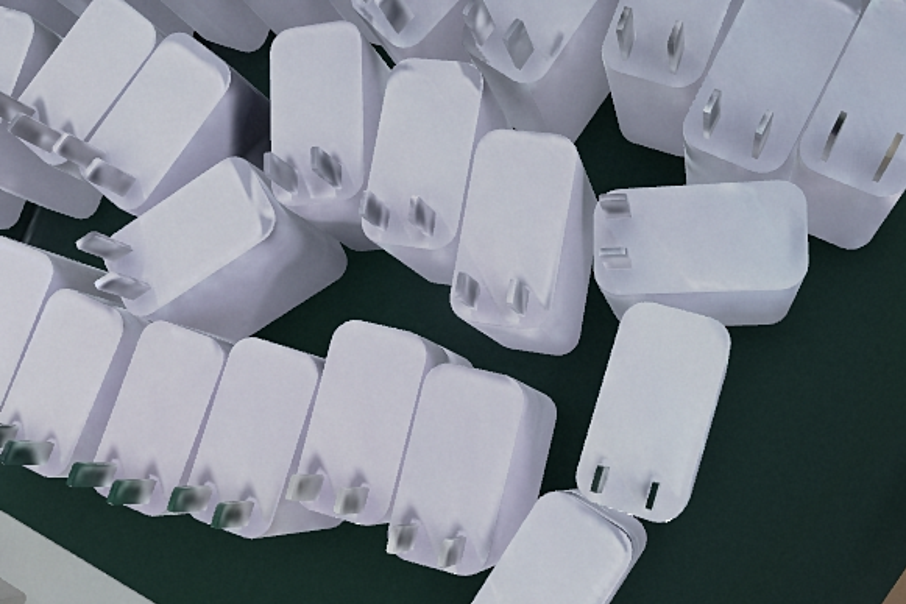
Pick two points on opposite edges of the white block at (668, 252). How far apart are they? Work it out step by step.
Physical size ≈ 5.1 cm
Endpoints: (594, 252), (807, 252)
Size in the image = 807 - 594 = 213 px
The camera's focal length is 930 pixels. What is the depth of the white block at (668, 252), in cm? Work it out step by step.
Depth = focal length · physical size / size in the image = 930 · 5.1 / 213 = 22.3 cm
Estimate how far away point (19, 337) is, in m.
0.26
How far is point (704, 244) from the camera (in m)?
0.22
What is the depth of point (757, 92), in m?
0.23
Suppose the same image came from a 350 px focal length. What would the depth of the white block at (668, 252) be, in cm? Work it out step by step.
Depth = focal length · physical size / size in the image = 350 · 5.1 / 213 = 8.4 cm
